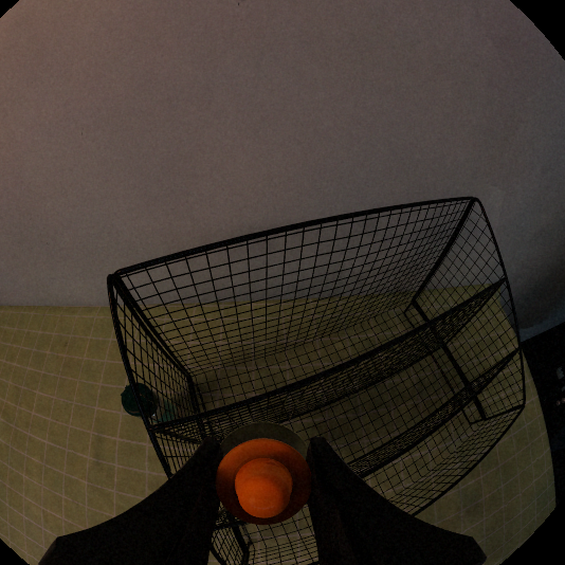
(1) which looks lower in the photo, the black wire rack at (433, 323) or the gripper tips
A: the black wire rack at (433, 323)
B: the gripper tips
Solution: B
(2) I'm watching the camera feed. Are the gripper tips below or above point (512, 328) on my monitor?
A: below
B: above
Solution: A
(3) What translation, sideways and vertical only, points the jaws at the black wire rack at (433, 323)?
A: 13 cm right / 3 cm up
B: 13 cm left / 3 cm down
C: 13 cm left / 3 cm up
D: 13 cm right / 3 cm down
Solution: A
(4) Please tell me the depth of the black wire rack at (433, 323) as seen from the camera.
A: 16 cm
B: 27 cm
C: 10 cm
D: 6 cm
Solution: A
